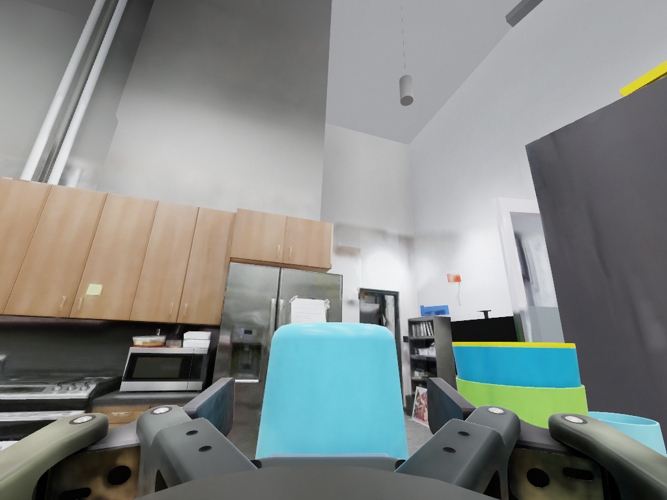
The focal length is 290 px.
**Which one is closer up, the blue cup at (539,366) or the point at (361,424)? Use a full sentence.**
In the depth comparison of the blue cup at (539,366) and the point at (361,424), the closer one is the point at (361,424).

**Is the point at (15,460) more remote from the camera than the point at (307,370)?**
No.

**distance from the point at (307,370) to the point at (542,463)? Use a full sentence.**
distance from the point at (307,370) to the point at (542,463) is roughly 72 mm

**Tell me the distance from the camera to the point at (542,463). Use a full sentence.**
The point at (542,463) lies at roughly 77 mm from the camera.

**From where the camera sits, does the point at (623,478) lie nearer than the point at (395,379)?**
Yes.

